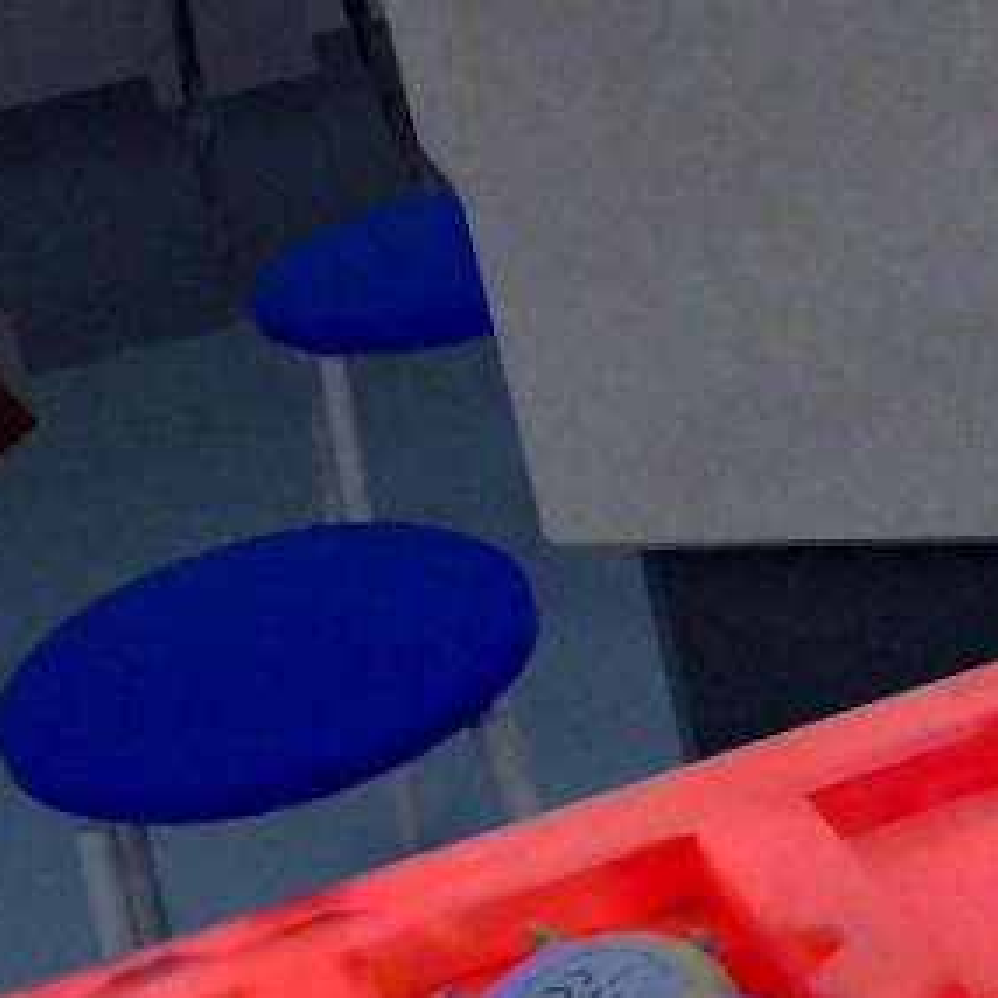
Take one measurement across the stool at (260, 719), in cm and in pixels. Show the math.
Physical span ≈ 29.3 cm
Endpoints: (31, 796), (538, 627)
Span in pixels = √((538 − 31)² + (796 − 627)²) = 534 px
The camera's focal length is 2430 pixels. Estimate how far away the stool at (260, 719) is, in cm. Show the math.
Distance from the camera = focal length × physical span / span in pixels = 2430 × 29.3 / 534 = 133.3 cm
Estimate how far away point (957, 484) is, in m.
0.701
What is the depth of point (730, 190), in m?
0.669
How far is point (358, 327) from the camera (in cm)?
186.3
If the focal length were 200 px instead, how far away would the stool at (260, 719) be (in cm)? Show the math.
Distance from the camera = focal length × physical span / span in pixels = 200 × 29.3 / 534 = 11.0 cm
